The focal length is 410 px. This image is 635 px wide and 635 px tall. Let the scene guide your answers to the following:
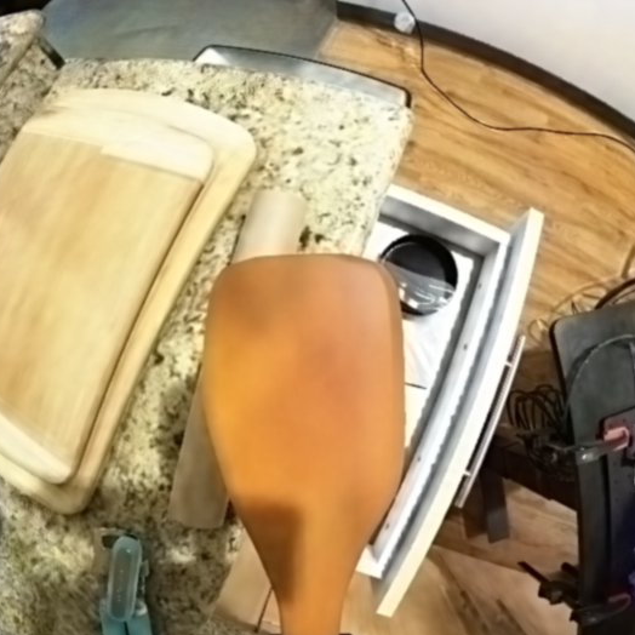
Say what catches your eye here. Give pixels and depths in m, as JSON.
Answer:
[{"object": "wooden cutting board", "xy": [90, 269], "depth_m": 0.331}, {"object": "wooden spatula", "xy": [273, 349], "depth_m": 0.144}]

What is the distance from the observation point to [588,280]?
1196mm

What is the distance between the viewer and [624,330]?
1.458ft

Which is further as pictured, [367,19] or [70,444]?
[367,19]

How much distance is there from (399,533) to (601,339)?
1.176 feet

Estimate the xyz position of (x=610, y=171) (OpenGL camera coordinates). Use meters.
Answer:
(1.166, 0.620, -1.269)

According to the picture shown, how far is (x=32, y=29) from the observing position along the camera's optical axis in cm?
33.2

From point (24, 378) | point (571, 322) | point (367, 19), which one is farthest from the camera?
point (367, 19)

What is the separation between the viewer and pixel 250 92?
394mm

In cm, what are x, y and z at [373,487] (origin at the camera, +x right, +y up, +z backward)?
(2.1, -6.2, -13.8)

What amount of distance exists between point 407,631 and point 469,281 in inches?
20.12

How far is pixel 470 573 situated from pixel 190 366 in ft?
2.965

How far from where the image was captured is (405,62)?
1.380 metres

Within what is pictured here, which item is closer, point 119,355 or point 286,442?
point 286,442

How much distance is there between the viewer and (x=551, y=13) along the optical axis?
992 mm

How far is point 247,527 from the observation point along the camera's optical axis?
0.132 meters

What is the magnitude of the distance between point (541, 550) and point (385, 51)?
191.8cm

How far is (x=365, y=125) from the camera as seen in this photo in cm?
37.9
